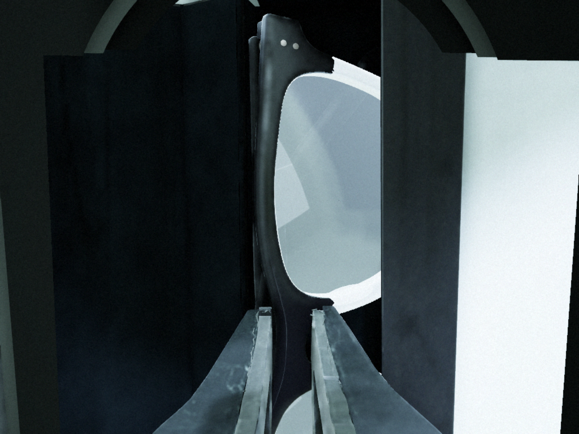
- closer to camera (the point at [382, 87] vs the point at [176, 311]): The point at [382, 87]
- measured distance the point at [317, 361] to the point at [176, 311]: 0.060 m
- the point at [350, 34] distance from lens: 0.126 m
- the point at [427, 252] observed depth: 0.108 m
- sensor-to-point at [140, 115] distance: 0.125 m
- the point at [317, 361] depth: 0.086 m
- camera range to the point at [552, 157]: 0.130 m
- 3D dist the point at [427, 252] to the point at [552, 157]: 0.051 m
